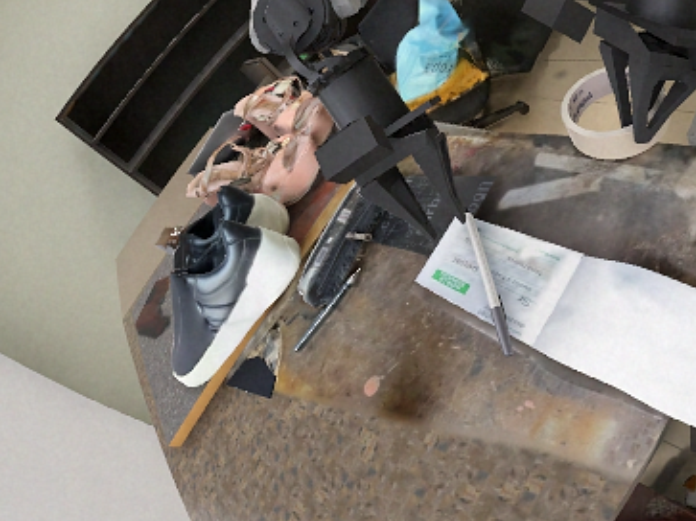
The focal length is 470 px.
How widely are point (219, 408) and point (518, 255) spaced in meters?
0.47

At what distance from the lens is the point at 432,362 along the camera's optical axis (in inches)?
17.35

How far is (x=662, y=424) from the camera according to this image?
0.27 metres

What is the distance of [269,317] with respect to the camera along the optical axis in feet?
2.21

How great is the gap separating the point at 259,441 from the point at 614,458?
41.2 centimetres

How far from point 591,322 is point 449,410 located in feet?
0.49

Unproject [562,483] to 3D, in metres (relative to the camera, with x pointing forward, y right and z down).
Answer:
(0.296, 0.158, 0.169)

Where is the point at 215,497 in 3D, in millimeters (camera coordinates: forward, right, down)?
(545, -178, 311)

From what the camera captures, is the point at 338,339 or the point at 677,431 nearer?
the point at 338,339

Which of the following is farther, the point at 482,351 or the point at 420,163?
the point at 482,351

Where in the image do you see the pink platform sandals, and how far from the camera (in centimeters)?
(294, 177), 69.1 centimeters

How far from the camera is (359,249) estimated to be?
61.3 cm

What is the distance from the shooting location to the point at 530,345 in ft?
1.20

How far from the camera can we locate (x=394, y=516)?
0.38 meters

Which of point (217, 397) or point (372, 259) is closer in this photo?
point (372, 259)

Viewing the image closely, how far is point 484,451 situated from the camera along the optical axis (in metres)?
0.35

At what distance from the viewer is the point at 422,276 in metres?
0.49

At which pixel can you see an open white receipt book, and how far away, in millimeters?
[604, 336], 321 millimeters

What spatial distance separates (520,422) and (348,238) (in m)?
0.32

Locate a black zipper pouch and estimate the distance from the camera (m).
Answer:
[323,271], 0.586 m
